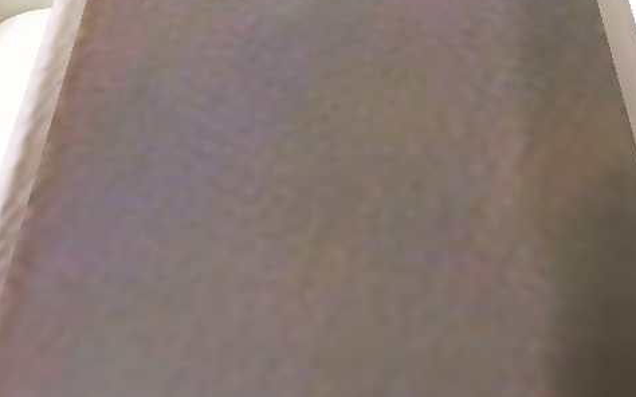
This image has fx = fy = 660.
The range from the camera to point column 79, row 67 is 0.06 meters.
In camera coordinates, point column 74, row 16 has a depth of 0.07 meters.
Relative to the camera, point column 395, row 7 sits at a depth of 0.07 meters.
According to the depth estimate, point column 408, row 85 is 0.06 meters from the camera.
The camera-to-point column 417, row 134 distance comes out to 0.06 meters.
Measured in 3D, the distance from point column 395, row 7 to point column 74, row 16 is 0.03 meters.
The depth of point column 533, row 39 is 0.06 meters.
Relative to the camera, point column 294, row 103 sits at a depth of 0.06 meters.
